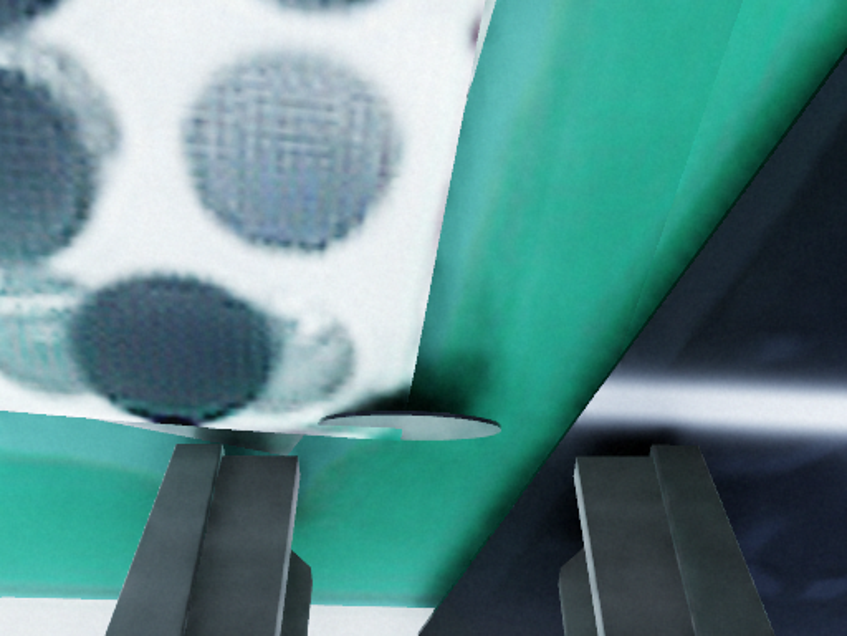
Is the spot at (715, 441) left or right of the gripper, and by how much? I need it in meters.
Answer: Right by 0.029 meters.
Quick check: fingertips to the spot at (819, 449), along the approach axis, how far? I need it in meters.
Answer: 0.006 meters.
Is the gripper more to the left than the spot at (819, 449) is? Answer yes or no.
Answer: Yes.
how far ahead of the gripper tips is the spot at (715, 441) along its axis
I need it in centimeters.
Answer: 0.5 centimeters.
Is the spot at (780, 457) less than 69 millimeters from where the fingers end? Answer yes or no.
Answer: Yes.
